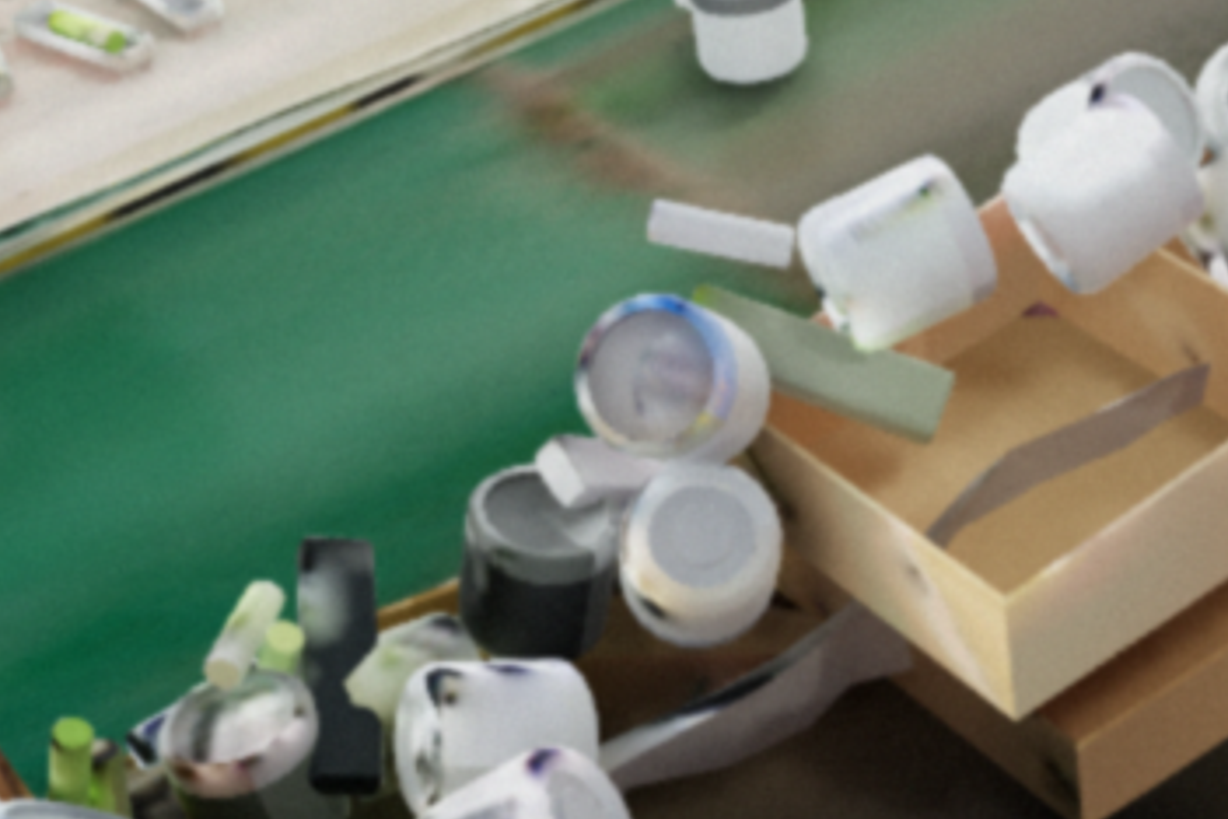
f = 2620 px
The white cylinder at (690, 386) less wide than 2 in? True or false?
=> False
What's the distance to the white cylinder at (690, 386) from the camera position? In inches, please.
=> 35.9
